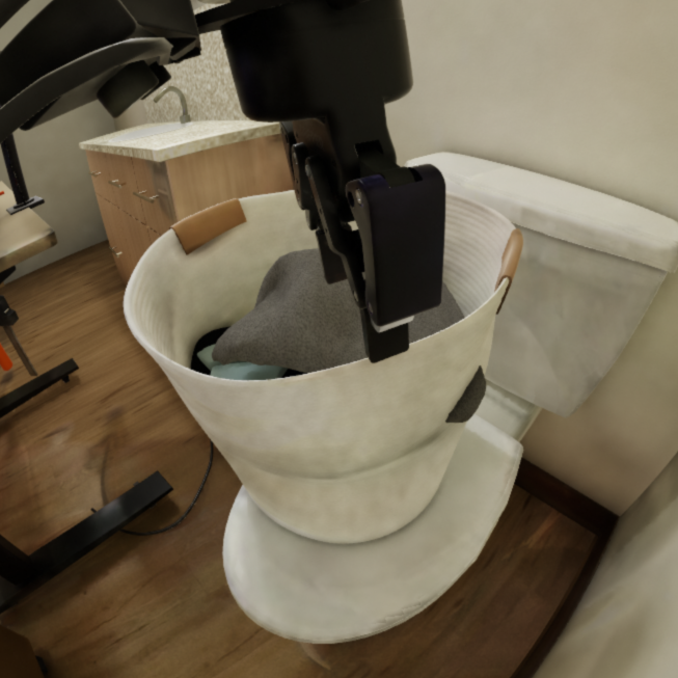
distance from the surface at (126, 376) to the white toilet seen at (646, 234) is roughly 1610 mm
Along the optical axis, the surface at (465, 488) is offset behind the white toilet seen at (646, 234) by 145 mm.
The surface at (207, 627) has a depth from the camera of 701 mm.
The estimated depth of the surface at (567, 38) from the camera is 437 mm.
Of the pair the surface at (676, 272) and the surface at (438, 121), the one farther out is the surface at (438, 121).
